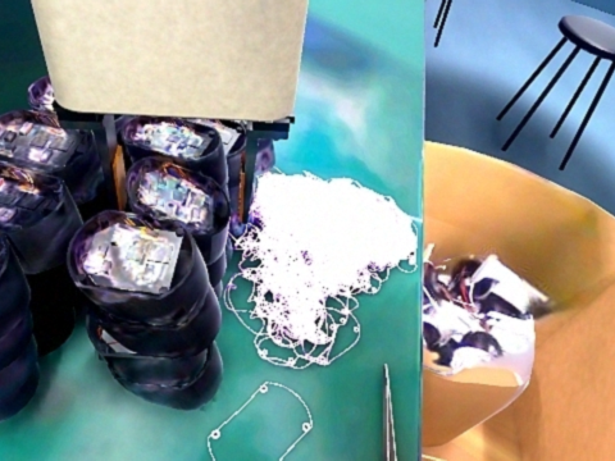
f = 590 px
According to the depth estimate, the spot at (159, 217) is 1.3 feet from the camera.
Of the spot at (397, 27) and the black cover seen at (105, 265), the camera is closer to the black cover seen at (105, 265).
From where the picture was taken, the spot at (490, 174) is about 4.8 feet away.
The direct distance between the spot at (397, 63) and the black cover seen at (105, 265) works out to 2.5 feet.
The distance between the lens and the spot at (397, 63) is 3.3 feet.
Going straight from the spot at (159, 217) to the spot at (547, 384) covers 4.7 feet.
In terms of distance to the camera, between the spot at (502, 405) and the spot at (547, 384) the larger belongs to the spot at (547, 384).
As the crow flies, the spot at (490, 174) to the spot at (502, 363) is 1.5 feet.
